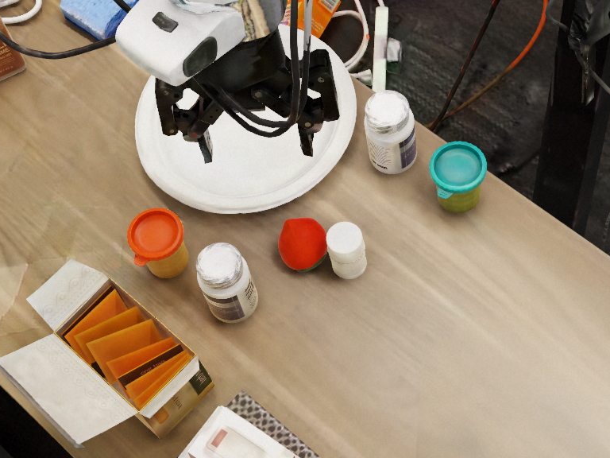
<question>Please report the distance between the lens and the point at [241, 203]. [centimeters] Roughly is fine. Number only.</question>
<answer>122</answer>
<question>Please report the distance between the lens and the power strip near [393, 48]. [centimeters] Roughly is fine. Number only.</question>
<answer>252</answer>
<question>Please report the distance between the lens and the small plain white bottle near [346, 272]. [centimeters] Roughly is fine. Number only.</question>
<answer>118</answer>
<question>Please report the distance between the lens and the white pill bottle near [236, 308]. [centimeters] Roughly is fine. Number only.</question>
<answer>116</answer>
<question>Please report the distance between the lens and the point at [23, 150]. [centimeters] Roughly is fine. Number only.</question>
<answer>130</answer>
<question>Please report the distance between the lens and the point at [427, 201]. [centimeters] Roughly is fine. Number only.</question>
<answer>122</answer>
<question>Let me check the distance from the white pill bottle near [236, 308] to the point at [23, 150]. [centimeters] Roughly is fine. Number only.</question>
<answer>30</answer>
